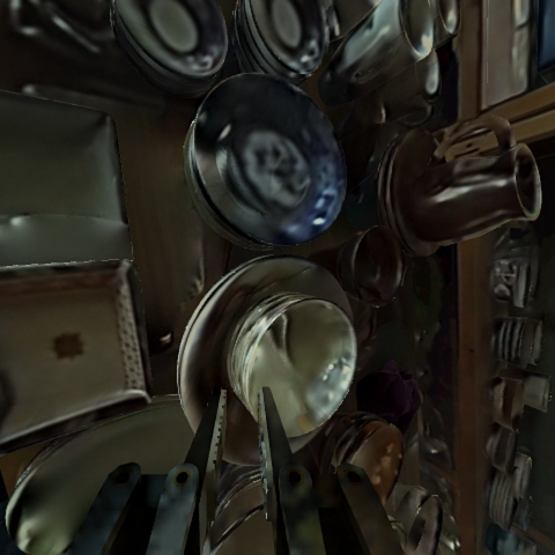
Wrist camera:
The fingertips would come level with the bowl at 286,342 after a forward move of 2.6 inches.
Aligning the claw with the bowl at 286,342 in the gripper's own frame takes 1.5 inches right and 0.6 inches up.
Counting only the direction the gripper points, the brown pitcher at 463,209 is ahead of the jaw tips by 4.9 inches.
Straight-line range from the fingertips to the dark round dishes at 254,148: 7.8 inches.
The lateral and vertical move bringing the gripper in line with the spot at 257,113 is 0.5 inches right and 8.4 inches up.
Laterally, the spot at 260,23 lies away from the gripper tips by 0.6 inches right.
The left/right displacement of the square plate at 57,367 relative to the tool tip is 5.1 inches left.
The gap from the gripper tips to the spot at 408,407 is around 16.3 inches.
